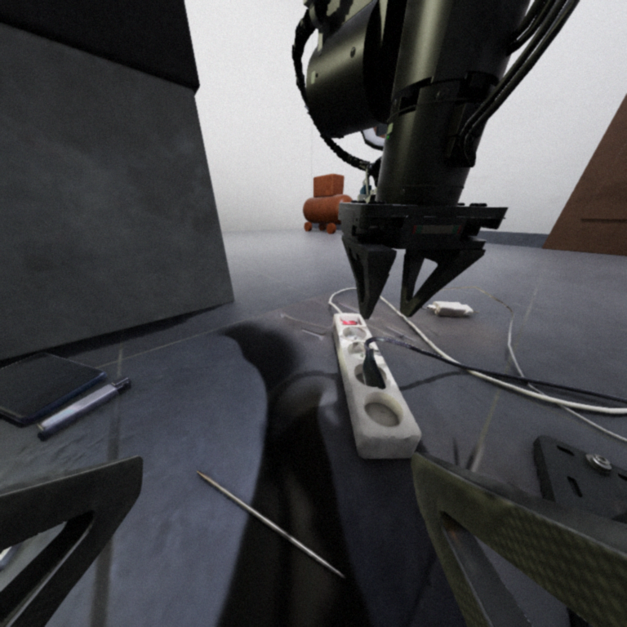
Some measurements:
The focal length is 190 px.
### How distant is the black plug @ (371, 370) from the white cable @ (620, 410), in centimeters? A rough figure will do. Write numbers in words.
thirty centimetres

### If I'm looking through this camera, how far away is the black plug @ (371, 370), in centimeters? A rough figure will do. Write numbers in words.
twenty-two centimetres

### How far does the camera sit from the black phone @ (50, 373), in centimeters? A rough figure will do. Write numbers in words.
twenty-six centimetres

### Tell me the distance from the viewpoint to the white cable @ (620, 410). Report lengths in centimeters. A rough figure will do. Write numbers in words.
twenty-three centimetres

### So how far away from us is the white charger @ (460, 311) in this picture, in centimeters? A rough figure will do. Write numbers in words.
forty-four centimetres

### How much distance separates the camera from point (171, 604), in centimeters? A rough figure will do. Write numbers in words.
eleven centimetres

### From the camera's point of view, is point (202, 500) more than 11 centimetres away?
yes

### How far into the scene is point (175, 117), counting from the camera, in centimeters? A rough figure will do. Write numbers in words.
thirty-two centimetres

